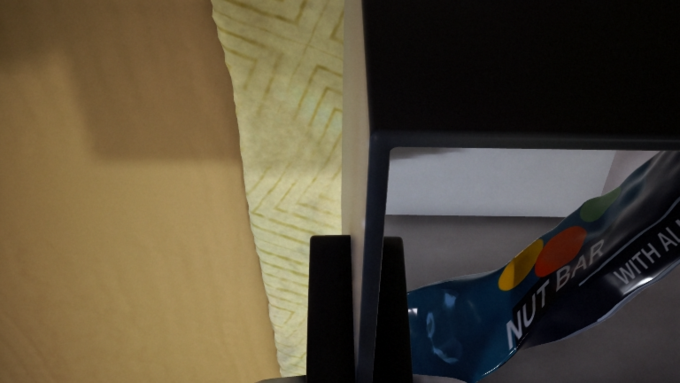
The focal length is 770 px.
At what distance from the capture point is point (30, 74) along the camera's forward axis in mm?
250

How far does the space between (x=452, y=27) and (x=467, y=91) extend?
12mm

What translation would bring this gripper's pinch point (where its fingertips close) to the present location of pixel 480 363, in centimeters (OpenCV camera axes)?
(2.7, 2.3, 2.7)

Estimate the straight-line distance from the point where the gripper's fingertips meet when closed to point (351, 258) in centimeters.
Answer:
1.2

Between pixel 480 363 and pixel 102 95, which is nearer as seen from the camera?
pixel 480 363

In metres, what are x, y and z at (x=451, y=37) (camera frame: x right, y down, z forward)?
(0.012, -0.017, 0.086)

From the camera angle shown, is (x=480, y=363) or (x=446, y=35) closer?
(x=446, y=35)

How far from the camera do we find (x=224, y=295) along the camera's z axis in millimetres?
334

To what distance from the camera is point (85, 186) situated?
28.7 centimetres

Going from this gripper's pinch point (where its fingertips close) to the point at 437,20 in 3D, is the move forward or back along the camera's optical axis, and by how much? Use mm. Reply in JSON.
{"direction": "back", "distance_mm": 49}

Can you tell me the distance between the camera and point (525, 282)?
6.39 inches

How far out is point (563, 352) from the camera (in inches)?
7.74

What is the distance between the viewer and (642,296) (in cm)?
21.0

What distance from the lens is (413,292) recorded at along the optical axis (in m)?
0.174

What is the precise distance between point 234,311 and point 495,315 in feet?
0.652

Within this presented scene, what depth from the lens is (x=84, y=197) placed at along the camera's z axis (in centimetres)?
29.1

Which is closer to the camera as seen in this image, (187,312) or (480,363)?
(480,363)

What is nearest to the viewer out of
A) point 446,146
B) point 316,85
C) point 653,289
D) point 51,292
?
point 446,146

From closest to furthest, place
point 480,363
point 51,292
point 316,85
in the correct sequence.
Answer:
1. point 480,363
2. point 316,85
3. point 51,292

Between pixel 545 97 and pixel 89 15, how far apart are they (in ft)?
0.620

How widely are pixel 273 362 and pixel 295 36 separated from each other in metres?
0.190

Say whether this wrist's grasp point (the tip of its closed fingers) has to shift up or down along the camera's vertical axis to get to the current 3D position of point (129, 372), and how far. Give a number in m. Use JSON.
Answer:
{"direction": "down", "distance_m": 0.075}

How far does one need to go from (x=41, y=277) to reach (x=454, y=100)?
0.287m

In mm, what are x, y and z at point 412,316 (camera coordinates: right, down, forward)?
(17, 29, 176)

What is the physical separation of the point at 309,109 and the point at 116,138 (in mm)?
71

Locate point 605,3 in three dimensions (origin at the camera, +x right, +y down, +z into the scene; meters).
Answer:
(0.032, -0.023, 0.092)

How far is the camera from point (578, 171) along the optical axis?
216 mm
